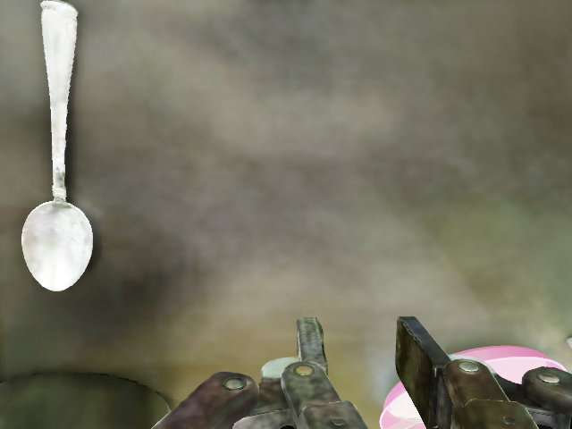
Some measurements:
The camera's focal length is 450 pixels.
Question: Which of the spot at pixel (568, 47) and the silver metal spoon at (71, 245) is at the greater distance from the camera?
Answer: the silver metal spoon at (71, 245)

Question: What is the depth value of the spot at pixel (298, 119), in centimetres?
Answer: ~23 centimetres

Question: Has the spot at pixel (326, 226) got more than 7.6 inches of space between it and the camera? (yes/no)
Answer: yes

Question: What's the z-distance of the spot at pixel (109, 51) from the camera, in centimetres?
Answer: ~19 centimetres

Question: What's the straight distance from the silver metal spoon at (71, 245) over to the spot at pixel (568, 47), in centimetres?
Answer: ~28 centimetres

